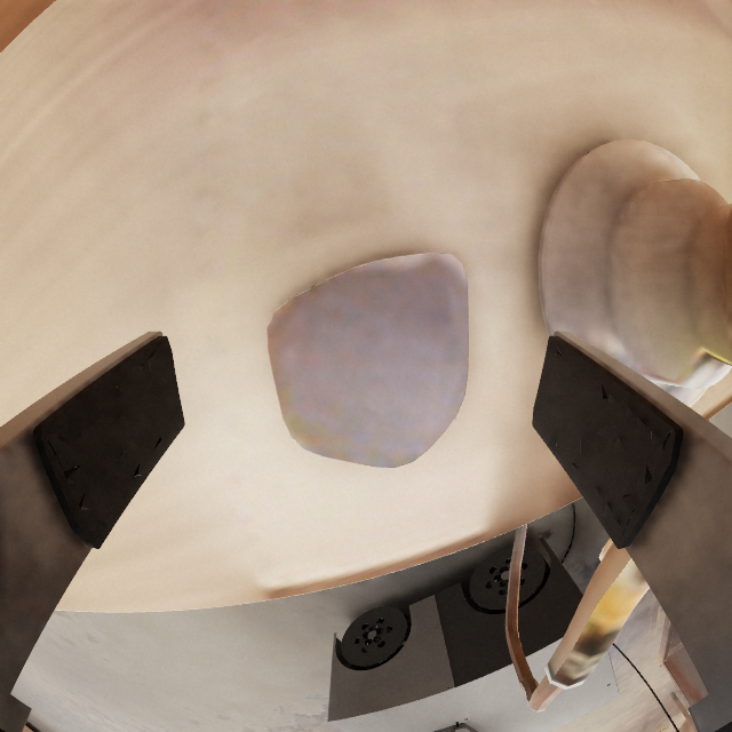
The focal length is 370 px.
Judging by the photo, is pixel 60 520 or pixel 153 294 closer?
pixel 60 520

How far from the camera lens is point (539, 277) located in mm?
118

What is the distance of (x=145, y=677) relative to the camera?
942 mm

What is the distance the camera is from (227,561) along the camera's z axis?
0.468 ft

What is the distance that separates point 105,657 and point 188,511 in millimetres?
1725

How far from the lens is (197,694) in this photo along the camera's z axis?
0.950 metres

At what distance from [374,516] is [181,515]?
0.084m

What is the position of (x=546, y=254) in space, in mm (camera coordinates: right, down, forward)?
(61, -38, 111)

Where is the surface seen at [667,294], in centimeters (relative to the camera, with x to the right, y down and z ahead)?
(9.1, -2.1, 8.4)

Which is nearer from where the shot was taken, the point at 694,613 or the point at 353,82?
the point at 694,613

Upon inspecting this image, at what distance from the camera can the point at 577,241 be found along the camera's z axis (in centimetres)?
10.5

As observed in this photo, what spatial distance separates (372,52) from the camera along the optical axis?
0.104 meters

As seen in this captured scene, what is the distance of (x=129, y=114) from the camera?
106mm

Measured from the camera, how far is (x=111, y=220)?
0.376ft

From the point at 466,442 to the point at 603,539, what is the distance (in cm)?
102.3

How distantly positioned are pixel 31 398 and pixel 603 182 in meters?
0.261

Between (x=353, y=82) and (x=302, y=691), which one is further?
(x=302, y=691)

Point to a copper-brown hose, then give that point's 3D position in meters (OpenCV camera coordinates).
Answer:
(541, 697), at (0.089, 0.168, 0.119)
